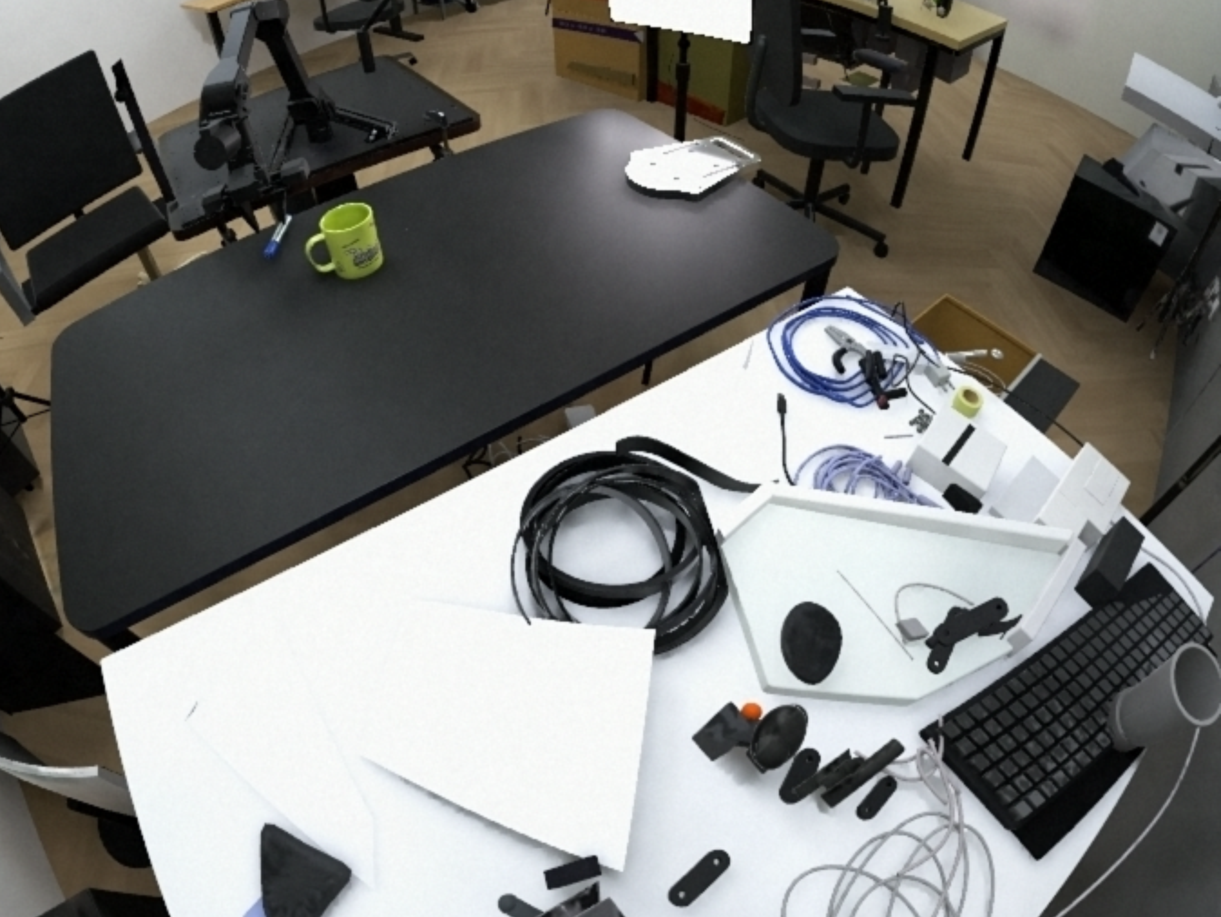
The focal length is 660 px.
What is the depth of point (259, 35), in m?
1.024
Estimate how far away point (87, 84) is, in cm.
172.9
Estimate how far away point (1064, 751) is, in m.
0.468
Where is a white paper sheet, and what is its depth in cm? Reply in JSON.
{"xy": [562, 691], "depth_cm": 57.6}
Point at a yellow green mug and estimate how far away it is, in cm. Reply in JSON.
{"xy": [346, 240], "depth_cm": 97.6}
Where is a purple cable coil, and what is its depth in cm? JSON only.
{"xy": [877, 464], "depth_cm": 74.4}
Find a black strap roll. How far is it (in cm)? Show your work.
Location: (538, 524)
Edges: (522, 509), (724, 572)
Apparent size = √((724 − 522)² + (572 − 509)²) = 212 px
Actual size ≈ 23.0 cm
Distance = focal length × actual size ÷ apparent size = 660 × 23.0 ÷ 212 = 71.6 cm
